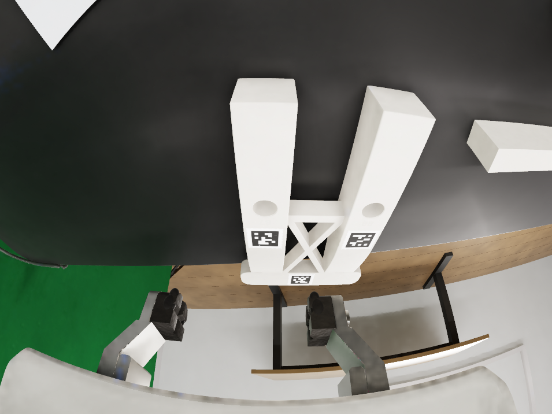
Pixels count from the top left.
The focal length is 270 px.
The range from the camera to the spot at pixel (286, 165) is 13.7 cm.
For the spot at pixel (544, 181) versus the spot at pixel (426, 383), the deeper object is the spot at pixel (544, 181).
The camera sees the spot at pixel (92, 304) at a depth of 82.9 cm.
For the spot at pixel (278, 346) versus the spot at pixel (372, 59), the deeper object is the spot at pixel (278, 346).
The distance from the camera to the spot at pixel (169, 305) is 10.0 cm.
The direct distance between the spot at pixel (278, 346) and the spot at pixel (426, 383) works out to 202.6 cm.
